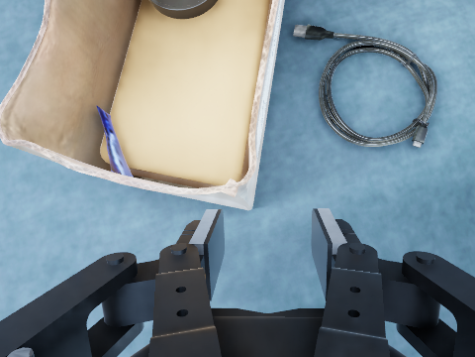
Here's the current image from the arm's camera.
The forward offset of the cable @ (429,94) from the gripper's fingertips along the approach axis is 21.8 cm.
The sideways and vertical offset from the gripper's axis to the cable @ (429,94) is 15.7 cm right and 4.9 cm up.
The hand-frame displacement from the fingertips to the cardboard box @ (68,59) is 13.6 cm left, 7.7 cm up and 11.1 cm forward.
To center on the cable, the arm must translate right.
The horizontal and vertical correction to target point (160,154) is 8.8 cm left and 0.4 cm up.
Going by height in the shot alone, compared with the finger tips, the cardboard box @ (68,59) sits higher.
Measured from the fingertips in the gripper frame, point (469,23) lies 20.8 cm right, 11.9 cm up and 26.5 cm forward.
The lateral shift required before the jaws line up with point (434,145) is 16.5 cm right.
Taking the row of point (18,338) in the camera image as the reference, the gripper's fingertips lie above it.
